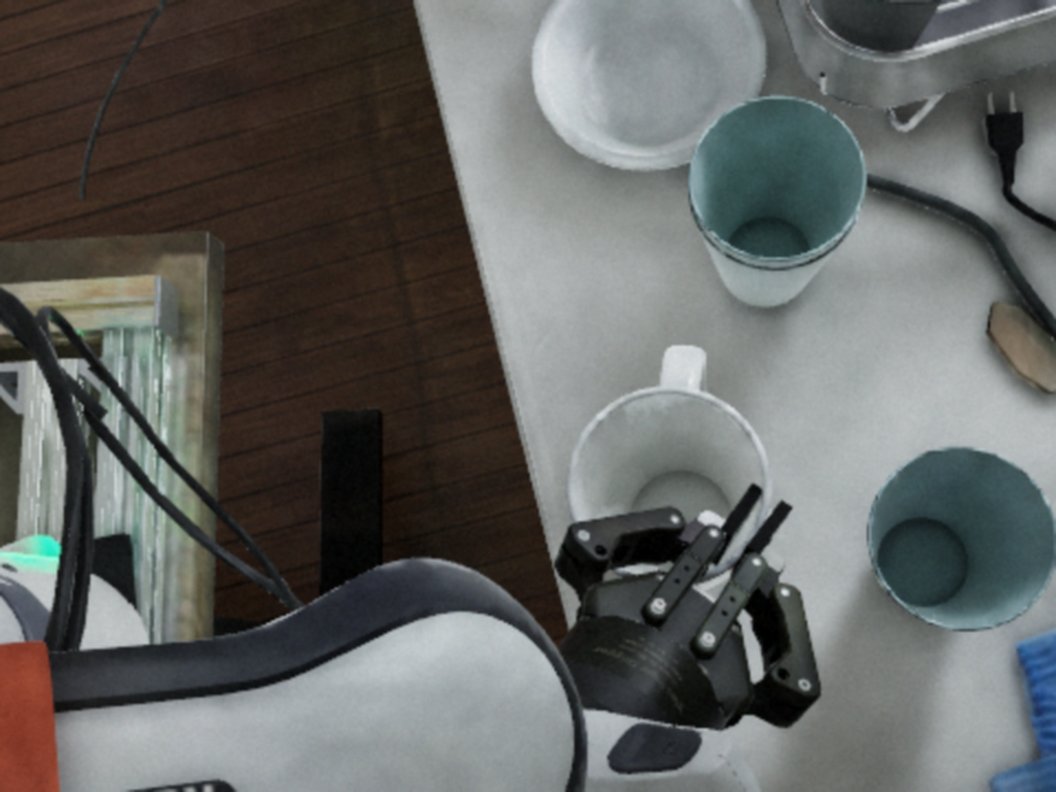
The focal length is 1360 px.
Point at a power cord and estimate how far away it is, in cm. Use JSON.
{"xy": [1008, 139], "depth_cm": 80.3}
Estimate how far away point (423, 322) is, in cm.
179.3
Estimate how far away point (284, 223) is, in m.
1.848
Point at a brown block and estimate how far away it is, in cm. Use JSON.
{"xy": [1030, 344], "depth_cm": 78.0}
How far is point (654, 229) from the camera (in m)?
0.832
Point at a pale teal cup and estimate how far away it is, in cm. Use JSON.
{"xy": [755, 190], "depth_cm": 77.3}
